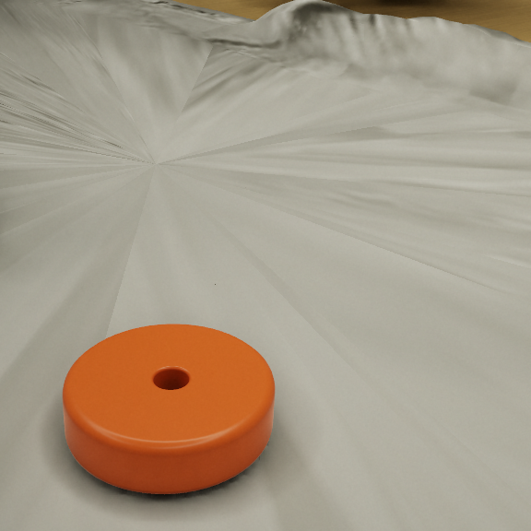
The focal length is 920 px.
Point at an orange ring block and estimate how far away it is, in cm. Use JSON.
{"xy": [147, 417], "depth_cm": 14.9}
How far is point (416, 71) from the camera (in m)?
0.35
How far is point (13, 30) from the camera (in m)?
0.35
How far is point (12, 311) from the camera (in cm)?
19.1
